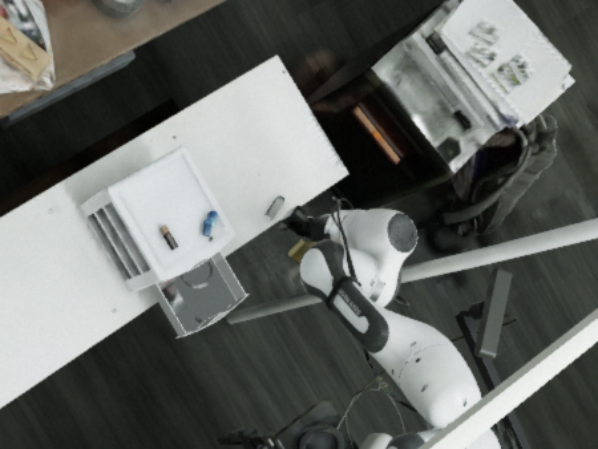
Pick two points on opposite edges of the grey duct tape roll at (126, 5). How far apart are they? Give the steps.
True size ≈ 10.2 cm
Opposite edges: (93, 3), (143, 3)
Size in the image = 143 - 93 = 50 px
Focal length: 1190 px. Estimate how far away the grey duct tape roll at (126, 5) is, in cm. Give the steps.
Distance from the camera = focal length · true size / size in the image = 1190 · 10.2 / 50 = 242.8 cm
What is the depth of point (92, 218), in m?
2.280
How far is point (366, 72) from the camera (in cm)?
303.2
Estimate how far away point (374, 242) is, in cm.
205.7
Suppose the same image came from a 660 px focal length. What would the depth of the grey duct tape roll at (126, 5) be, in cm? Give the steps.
Distance from the camera = focal length · true size / size in the image = 660 · 10.2 / 50 = 134.6 cm
